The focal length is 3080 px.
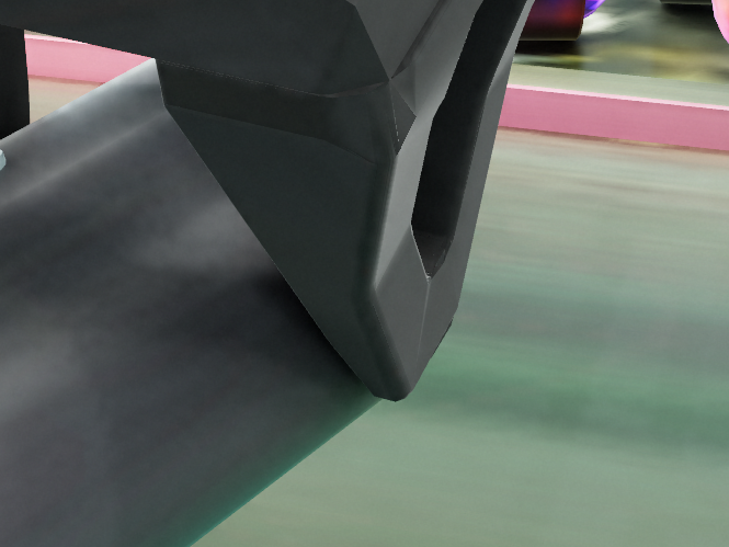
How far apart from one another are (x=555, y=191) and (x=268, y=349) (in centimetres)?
37.1

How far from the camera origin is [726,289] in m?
0.59

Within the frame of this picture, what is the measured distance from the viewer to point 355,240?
261mm

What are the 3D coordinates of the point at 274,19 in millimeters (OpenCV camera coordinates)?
(-7, -19, 233)

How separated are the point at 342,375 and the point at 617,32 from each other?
0.52m

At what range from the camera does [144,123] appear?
300 millimetres

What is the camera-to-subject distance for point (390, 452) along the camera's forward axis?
494 mm

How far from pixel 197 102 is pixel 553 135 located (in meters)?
0.47

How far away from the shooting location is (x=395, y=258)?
0.929 feet

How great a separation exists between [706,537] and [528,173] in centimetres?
22.6

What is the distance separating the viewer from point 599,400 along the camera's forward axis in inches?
20.51

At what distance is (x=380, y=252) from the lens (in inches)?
10.57

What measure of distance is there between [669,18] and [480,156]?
54.3cm

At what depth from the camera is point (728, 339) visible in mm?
556

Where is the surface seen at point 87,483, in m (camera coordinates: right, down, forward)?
(-0.024, 0.019, 0.270)

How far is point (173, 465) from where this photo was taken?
281 mm

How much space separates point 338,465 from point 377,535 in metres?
0.03

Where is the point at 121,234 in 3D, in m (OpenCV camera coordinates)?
(-0.022, -0.004, 0.284)
